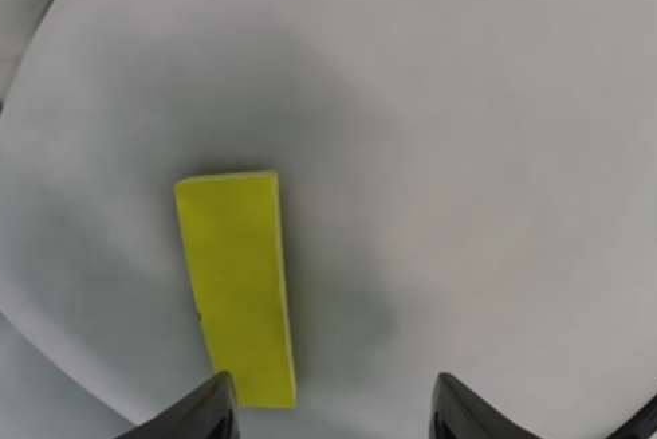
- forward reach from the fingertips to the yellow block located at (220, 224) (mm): 23
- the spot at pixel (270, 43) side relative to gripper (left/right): left
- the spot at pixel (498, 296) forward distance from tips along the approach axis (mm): 38
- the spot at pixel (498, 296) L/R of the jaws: right
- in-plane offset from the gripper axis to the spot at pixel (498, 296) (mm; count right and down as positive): [67, -10]
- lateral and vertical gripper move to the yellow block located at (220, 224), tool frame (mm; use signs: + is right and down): [-34, -45]
